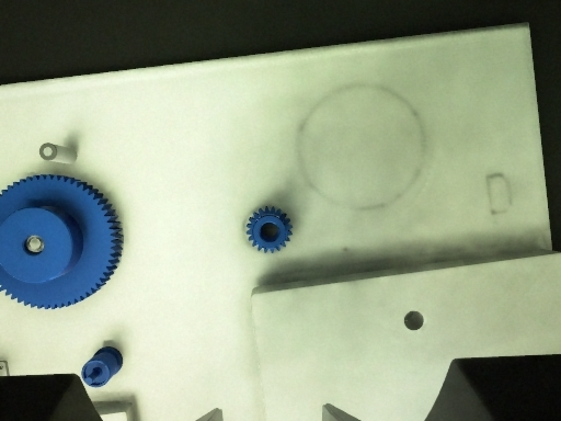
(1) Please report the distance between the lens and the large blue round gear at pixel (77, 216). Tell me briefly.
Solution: Estimated at 183 millimeters.
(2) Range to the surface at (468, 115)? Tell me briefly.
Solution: 196 millimeters, roughly.
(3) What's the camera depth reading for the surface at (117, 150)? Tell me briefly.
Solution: I'd estimate 192 millimeters.
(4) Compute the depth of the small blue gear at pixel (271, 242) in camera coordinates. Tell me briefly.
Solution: 175 millimeters.
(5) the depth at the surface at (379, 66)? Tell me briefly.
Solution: It's about 194 millimeters away.
